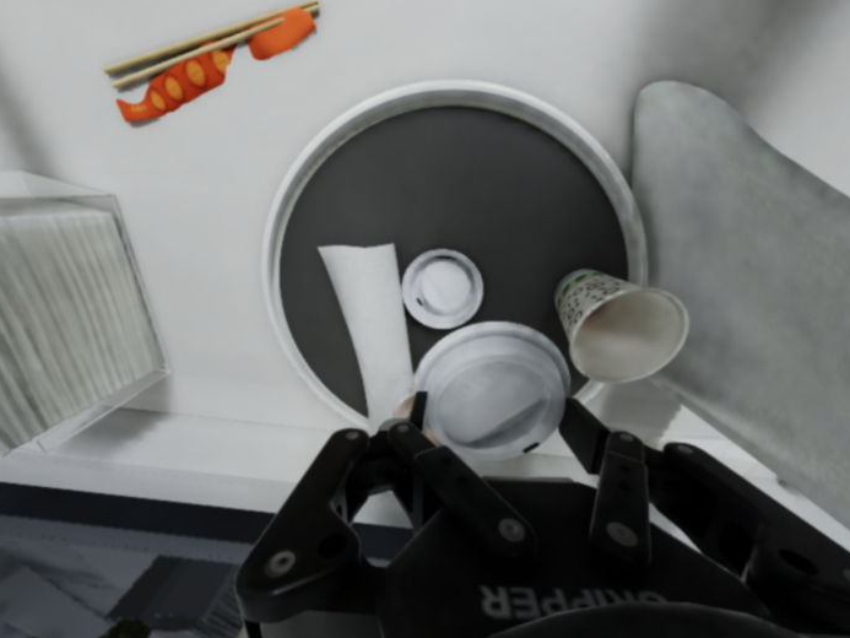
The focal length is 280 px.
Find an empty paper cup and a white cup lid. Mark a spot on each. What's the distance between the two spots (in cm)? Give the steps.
Empty paper cup: at (602, 311), depth ≈ 32.6 cm
White cup lid: at (434, 295), depth ≈ 33.6 cm
Gap across the image ≈ 19.5 cm
Depth gap = 33.6 − 32.6 = 1.0 cm
Total distance = √(gap across the image² + depth gap²) = √(19.5² + 1.0²) = 19.5 cm
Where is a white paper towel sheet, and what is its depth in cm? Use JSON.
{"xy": [382, 314], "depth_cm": 31.0}
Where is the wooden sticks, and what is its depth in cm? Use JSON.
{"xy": [225, 32], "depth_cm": 24.9}
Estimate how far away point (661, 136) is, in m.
0.244
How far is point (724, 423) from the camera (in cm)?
25.3
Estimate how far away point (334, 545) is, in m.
0.067
